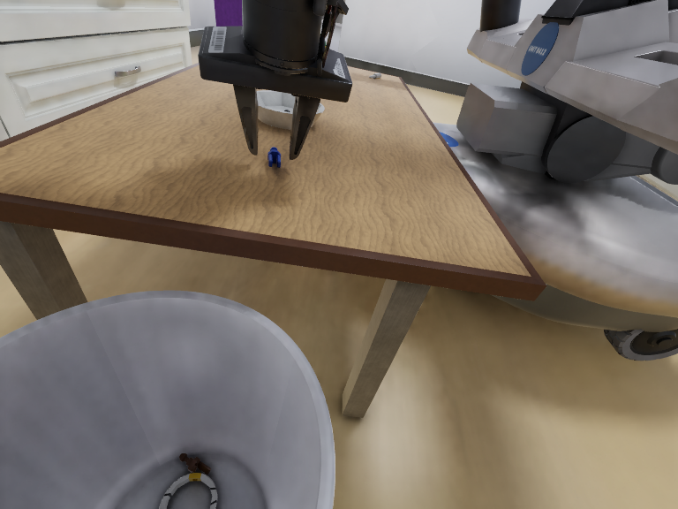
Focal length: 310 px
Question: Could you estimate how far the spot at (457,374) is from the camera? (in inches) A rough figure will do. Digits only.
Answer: 20

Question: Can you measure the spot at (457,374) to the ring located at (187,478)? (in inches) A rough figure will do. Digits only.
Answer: 16

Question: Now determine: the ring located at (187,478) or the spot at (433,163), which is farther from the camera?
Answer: spot at (433,163)

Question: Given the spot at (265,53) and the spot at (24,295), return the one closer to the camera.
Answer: spot at (265,53)

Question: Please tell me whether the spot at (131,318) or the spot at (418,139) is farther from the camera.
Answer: spot at (418,139)

